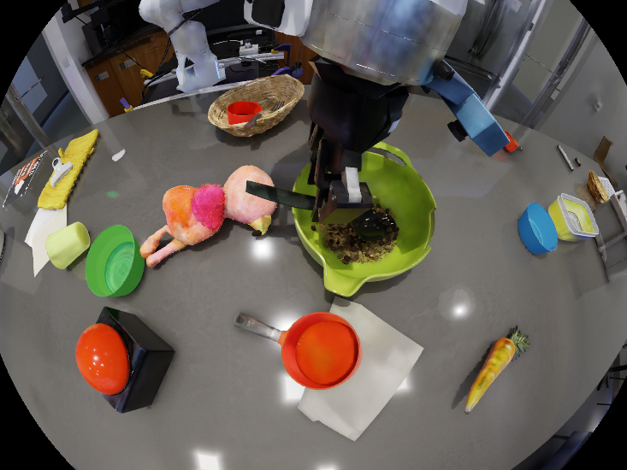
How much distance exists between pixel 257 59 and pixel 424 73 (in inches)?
35.46

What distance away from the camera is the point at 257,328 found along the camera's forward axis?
26.3 centimetres

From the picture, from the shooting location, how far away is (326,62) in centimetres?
10.8

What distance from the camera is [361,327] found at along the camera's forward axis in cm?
29.3

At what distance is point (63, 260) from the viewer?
0.261 m

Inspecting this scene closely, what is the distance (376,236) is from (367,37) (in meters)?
0.282

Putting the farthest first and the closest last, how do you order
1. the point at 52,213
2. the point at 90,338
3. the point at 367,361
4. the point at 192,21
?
the point at 192,21
the point at 52,213
the point at 367,361
the point at 90,338

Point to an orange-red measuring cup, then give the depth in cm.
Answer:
(316, 357), 26.4 cm

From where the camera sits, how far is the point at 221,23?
2.781 feet

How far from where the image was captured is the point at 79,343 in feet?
0.490

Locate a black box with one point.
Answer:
(116, 362)

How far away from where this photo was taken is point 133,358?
0.611ft

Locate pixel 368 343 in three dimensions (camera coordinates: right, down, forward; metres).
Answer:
(0.072, 0.144, 0.284)

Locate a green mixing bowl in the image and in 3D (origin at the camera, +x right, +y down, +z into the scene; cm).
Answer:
(417, 223), at (15.0, -1.6, 31.6)

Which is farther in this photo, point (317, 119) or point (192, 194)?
point (192, 194)

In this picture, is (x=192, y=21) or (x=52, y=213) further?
(x=192, y=21)

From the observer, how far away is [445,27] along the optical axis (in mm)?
66

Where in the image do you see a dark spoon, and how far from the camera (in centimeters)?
(288, 195), 26.4 centimeters

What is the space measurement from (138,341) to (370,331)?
0.295m

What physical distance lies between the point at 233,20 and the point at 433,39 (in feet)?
4.669

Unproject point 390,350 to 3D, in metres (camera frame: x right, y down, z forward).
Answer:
(0.103, 0.157, 0.279)
